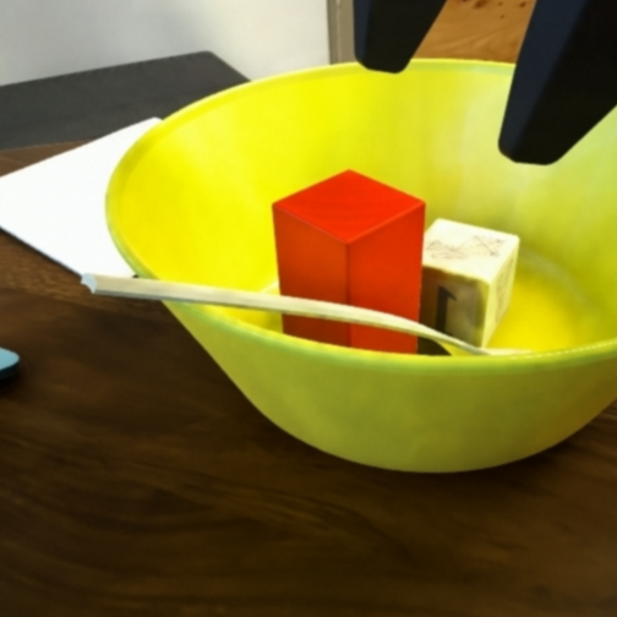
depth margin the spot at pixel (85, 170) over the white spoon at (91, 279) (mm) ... 218
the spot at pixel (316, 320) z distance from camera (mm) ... 198
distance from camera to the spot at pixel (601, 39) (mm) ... 102
